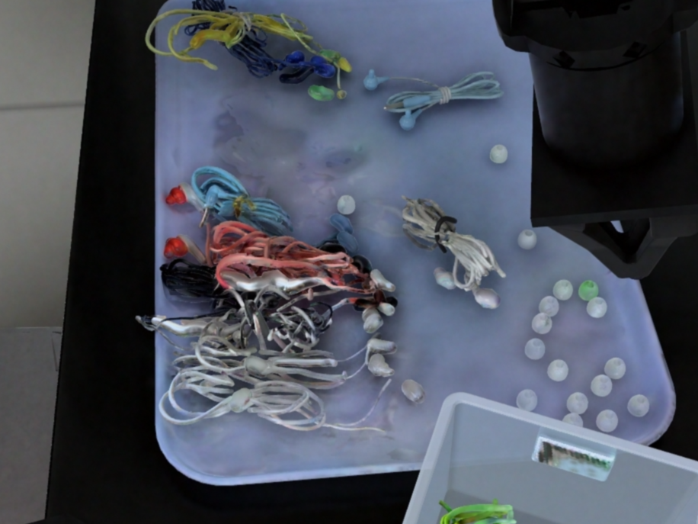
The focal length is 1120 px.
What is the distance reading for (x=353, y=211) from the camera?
0.661 m

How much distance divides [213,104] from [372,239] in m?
0.148

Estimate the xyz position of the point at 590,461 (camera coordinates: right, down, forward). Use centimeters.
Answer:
(10.6, 8.8, 49.4)

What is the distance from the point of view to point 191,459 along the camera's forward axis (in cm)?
55.5

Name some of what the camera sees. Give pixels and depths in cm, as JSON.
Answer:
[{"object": "navy earphones", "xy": [289, 59], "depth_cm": 71.9}, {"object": "pink earphones", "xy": [318, 270], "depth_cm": 59.4}, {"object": "sky blue earphones", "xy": [241, 210], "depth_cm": 63.4}]

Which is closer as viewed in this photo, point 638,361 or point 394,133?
point 638,361

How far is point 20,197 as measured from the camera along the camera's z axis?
1255 millimetres

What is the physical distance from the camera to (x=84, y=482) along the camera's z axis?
21.67 inches

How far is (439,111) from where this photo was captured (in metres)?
0.714

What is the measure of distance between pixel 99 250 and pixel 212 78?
0.153 m

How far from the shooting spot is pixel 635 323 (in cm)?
60.5

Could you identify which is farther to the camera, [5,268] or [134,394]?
[5,268]

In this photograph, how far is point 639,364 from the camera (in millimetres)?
595

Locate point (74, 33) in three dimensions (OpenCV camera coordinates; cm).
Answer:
(-35.2, -29.2, 142.8)

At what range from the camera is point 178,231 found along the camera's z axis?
64.7 cm

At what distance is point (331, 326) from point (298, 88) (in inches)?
7.41

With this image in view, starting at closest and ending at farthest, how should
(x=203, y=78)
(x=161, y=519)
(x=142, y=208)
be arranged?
1. (x=161, y=519)
2. (x=142, y=208)
3. (x=203, y=78)

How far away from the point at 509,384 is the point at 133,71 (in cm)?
32.9
